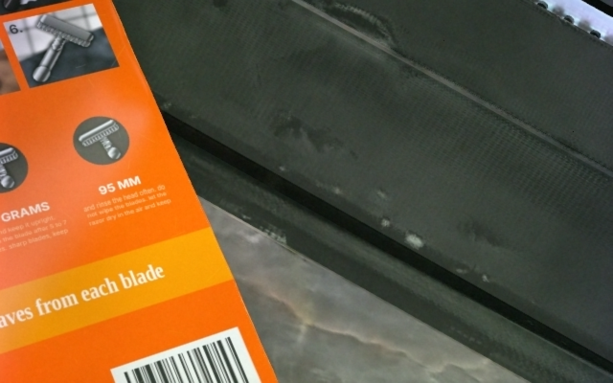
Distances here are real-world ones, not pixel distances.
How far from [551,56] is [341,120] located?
8.5cm

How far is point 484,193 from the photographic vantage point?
39.8 cm

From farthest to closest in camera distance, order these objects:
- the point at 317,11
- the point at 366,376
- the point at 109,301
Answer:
the point at 317,11, the point at 366,376, the point at 109,301

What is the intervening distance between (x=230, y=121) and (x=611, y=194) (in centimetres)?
13.3

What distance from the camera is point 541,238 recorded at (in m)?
0.395

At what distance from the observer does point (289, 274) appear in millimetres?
367

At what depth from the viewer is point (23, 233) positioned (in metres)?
0.326

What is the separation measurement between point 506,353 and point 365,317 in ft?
0.165

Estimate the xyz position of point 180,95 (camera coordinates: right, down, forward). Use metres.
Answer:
(-0.041, -0.031, 0.387)

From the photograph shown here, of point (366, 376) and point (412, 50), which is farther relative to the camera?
point (412, 50)

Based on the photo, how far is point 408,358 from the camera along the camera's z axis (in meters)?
0.364

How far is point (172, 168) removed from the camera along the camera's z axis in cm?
34.6

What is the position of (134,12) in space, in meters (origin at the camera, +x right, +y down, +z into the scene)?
(-0.057, -0.059, 0.398)

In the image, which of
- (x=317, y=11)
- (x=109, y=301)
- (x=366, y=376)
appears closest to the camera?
(x=109, y=301)

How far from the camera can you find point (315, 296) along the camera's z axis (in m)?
0.366

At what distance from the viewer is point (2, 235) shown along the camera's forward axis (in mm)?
324

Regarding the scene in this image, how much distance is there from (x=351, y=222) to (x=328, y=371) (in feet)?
0.172

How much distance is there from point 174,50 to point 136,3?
21mm

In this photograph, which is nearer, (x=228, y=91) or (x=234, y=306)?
(x=234, y=306)

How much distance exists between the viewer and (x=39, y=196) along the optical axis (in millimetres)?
332

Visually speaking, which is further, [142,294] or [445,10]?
[445,10]

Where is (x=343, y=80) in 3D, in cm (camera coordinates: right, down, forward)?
(1.2, -3.7, 40.5)

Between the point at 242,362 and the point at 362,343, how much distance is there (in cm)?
5.1
